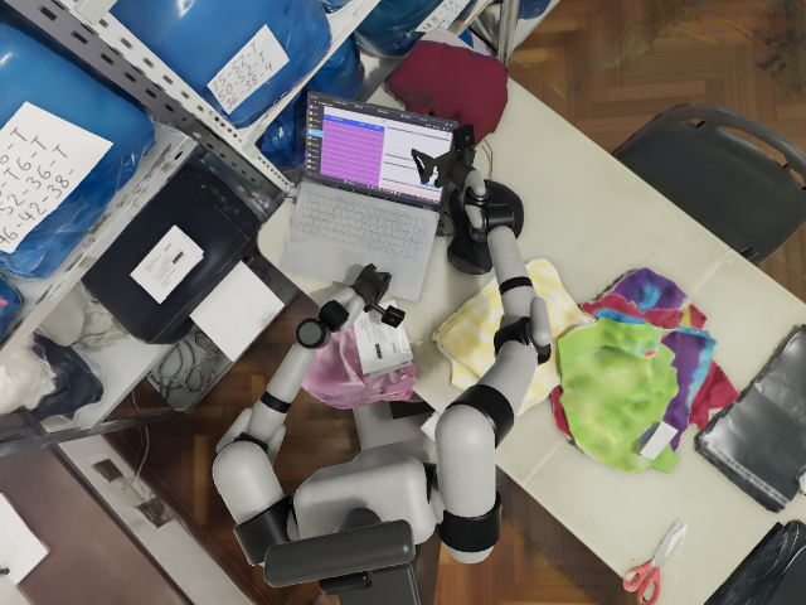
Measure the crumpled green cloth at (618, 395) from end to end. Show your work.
Actual size ≈ 33.1 cm
Edge pixels: (597, 461), (642, 324)
Size in the image = √((642 - 597)² + (461 - 324)²) = 144 px
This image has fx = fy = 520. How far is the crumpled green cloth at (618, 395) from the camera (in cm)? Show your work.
Depth = focal length × actual size / size in the image = 520 × 33.1 / 144 = 119.5 cm
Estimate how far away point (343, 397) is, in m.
1.334
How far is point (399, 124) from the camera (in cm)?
117.1
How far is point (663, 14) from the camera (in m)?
1.943
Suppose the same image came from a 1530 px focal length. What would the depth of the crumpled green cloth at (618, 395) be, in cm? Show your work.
Depth = focal length × actual size / size in the image = 1530 × 33.1 / 144 = 351.7 cm
